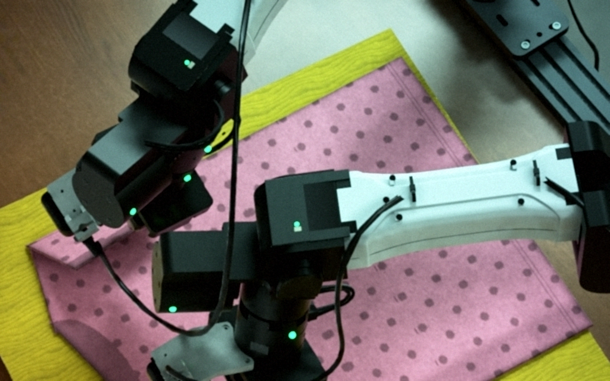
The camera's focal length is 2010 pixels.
- Could you estimate how far the spot at 250,219 is from the camera? (Unit: feet)
- The depth of the spot at 250,219 is 6.1 feet.
- Is the separation between the spot at 609,317 and the camera under 3 feet?
- No.
- From the camera, how far is the spot at 335,127? (Unit: feet)
- Looking through the camera, the spot at 335,127 is about 6.3 feet away.
